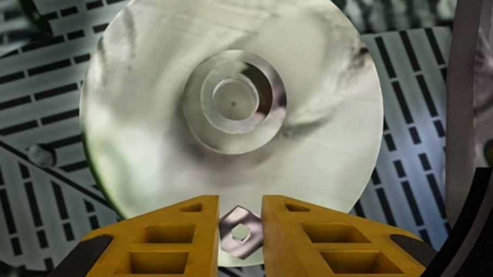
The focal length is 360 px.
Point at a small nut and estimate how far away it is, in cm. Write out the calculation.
Location: (231, 221)
Endpoints: (238, 205), (243, 260)
Span in pixels = sqrt((243 - 238)**2 + (260 - 205)**2) = 55 px
True span ~ 1.4 cm
Depth = focal length * true span / span in pixels = 360 * 1.4 / 55 = 9.2 cm
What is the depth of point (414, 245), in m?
0.066
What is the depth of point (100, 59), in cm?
16.2
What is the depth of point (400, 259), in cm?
6.1
